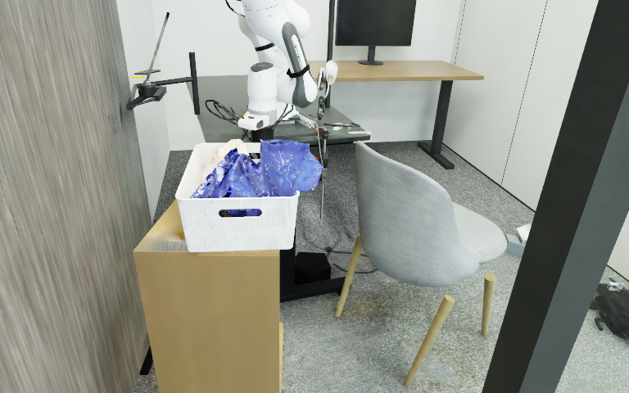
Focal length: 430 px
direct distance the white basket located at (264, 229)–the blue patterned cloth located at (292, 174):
0.5 feet
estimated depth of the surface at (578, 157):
2.2 feet
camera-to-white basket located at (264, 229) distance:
3.5 feet
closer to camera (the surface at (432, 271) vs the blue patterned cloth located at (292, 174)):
The blue patterned cloth located at (292, 174)
